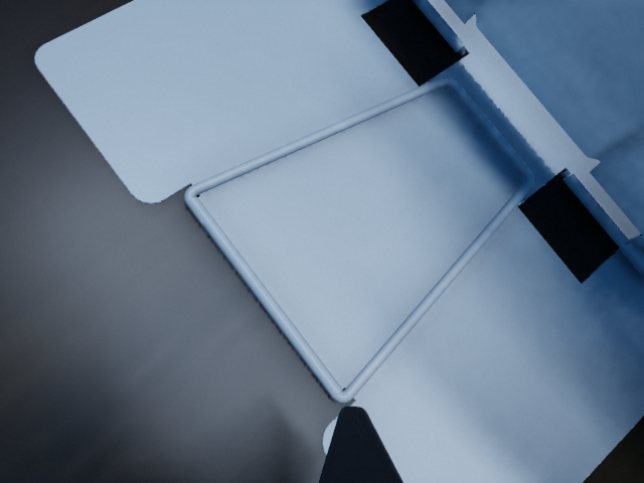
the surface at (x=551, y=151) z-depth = 8.5 inches.
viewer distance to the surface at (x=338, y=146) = 7.8 inches.
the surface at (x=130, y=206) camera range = 7.1 inches.
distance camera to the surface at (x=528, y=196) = 8.2 inches.
